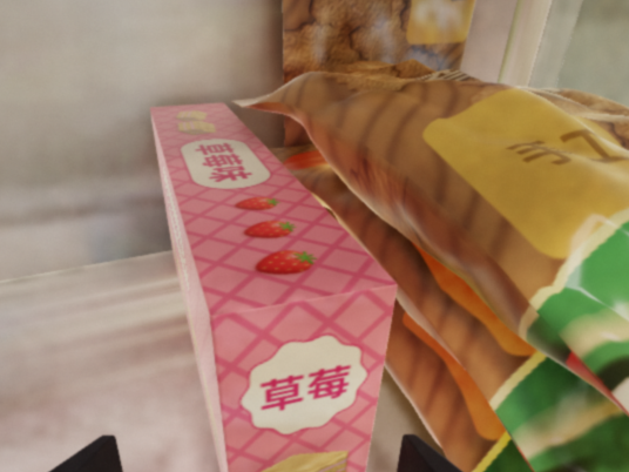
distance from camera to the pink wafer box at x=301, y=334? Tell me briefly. Roughly 9.2 centimeters from the viewpoint.
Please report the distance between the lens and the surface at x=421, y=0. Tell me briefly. It's roughly 27.0 centimeters from the lens.
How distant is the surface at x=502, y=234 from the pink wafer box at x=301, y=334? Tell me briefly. Roughly 4.8 centimeters in a straight line.
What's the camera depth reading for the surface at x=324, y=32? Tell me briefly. That's 25.8 centimeters.
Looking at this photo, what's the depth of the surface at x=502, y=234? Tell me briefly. Somewhere near 10.0 centimeters.
